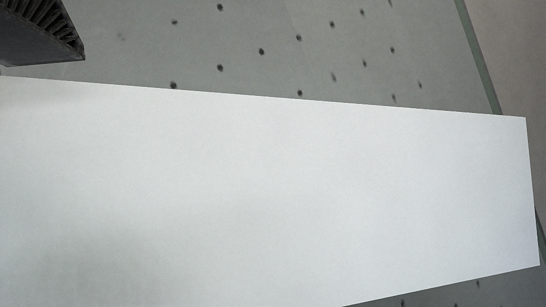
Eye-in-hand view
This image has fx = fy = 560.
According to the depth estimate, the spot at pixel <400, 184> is 0.304 m from the camera.
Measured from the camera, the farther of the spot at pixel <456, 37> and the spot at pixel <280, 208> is the spot at pixel <456, 37>.
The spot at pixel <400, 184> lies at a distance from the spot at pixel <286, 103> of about 0.085 m.
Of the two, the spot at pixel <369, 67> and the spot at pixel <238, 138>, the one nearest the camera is the spot at pixel <238, 138>.
